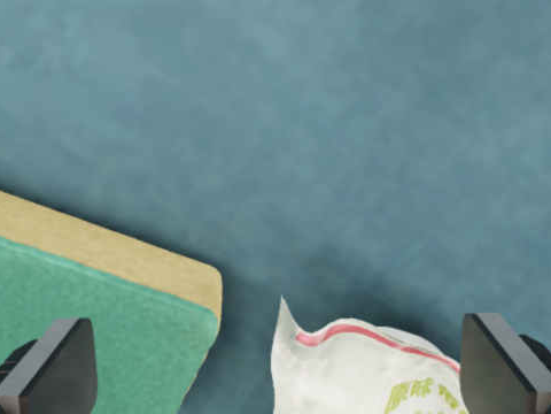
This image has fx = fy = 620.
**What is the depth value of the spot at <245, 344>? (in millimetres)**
240 millimetres

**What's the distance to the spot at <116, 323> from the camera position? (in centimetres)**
19.5 centimetres

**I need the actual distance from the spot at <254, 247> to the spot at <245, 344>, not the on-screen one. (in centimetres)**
4.2 centimetres

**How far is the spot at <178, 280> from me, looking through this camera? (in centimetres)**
20.6 centimetres

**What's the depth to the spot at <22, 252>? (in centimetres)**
18.4 centimetres

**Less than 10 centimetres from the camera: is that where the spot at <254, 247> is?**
no

